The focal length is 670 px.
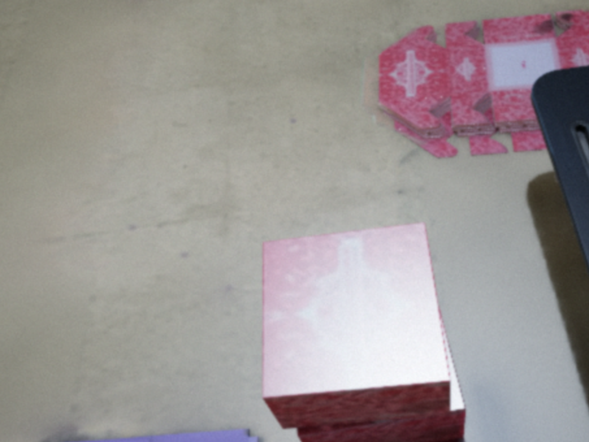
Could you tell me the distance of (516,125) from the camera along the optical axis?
1.27m

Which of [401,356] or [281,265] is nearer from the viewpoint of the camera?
[401,356]

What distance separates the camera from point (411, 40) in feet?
4.72

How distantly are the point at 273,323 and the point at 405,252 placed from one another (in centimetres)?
12.2

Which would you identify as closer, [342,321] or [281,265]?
[342,321]

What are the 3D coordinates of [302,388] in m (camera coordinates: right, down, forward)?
(0.006, 0.125, 0.502)

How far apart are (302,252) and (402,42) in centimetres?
99.2

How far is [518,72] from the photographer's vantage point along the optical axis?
4.368 feet

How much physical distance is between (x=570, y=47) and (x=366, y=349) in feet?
3.51

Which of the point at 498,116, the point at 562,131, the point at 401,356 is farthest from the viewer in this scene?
the point at 498,116

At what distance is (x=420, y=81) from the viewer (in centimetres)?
136.7

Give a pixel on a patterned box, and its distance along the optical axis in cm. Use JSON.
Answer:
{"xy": [379, 324], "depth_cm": 51.9}

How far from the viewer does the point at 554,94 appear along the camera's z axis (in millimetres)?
990

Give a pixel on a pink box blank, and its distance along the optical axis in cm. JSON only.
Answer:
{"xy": [453, 68], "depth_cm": 137.0}

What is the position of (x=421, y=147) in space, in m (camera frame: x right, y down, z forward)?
(0.249, -0.143, 1.301)

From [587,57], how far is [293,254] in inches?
39.79

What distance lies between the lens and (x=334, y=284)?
1.793 feet

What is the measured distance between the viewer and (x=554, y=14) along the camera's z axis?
4.628ft

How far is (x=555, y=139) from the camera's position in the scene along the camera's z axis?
94.4cm
